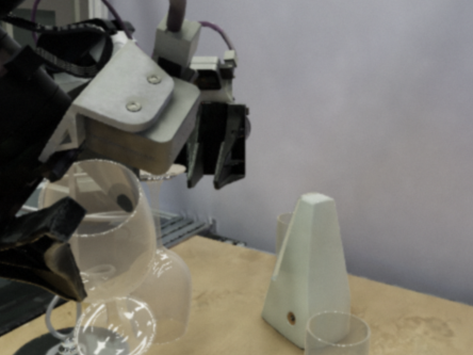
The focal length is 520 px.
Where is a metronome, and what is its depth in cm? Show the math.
Pixel: (306, 271)
Endpoints: (292, 343), (338, 223)
Size in the image = √((338 − 292)² + (343 − 223)²) = 129 px
True size ≈ 17.6 cm
Depth = focal length × true size ÷ size in the image = 520 × 17.6 ÷ 129 = 70.9 cm
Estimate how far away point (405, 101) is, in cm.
89.4
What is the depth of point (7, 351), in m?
0.67
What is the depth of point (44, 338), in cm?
66.6
